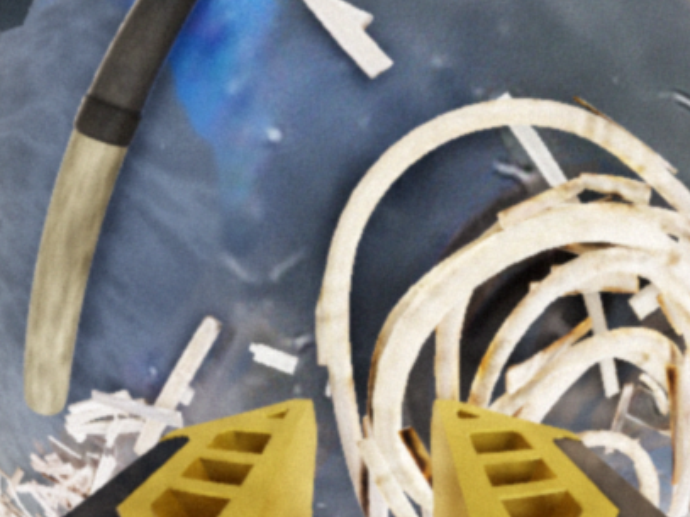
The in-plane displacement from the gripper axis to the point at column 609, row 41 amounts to 0.095 m right and 0.110 m up.
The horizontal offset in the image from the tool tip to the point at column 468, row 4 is 0.034 m right.
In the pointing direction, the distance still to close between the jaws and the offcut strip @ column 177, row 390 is 0.048 m.
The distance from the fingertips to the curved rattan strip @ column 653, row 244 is 0.090 m.
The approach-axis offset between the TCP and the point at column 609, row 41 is 0.077 m.
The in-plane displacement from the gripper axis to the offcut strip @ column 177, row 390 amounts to 0.091 m left and 0.043 m down.
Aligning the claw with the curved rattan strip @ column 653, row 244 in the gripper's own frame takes 0.078 m right and 0.042 m up.
